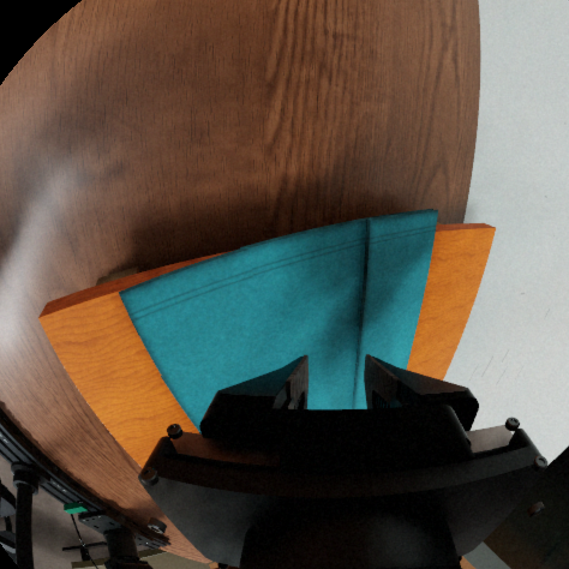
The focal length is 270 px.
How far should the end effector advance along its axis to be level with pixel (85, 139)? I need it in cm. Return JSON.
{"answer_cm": 3.3}
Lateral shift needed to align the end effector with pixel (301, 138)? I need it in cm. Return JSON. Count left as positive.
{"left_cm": 2.8}
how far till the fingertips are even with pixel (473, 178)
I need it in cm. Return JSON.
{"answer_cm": 30.2}
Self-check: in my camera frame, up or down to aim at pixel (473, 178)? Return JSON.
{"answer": "up"}
